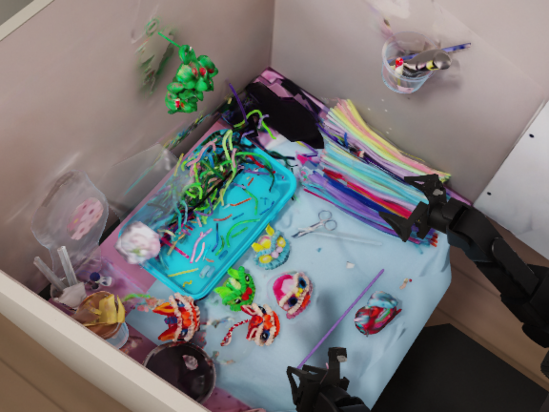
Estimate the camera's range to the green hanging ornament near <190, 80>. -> around 117 cm
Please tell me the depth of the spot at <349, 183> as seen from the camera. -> around 161 cm
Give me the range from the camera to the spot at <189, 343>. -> around 143 cm
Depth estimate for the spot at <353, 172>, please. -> around 159 cm
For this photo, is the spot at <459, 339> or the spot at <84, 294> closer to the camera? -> the spot at <84, 294>
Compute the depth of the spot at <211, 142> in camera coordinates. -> around 147 cm
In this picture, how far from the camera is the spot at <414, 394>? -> around 195 cm
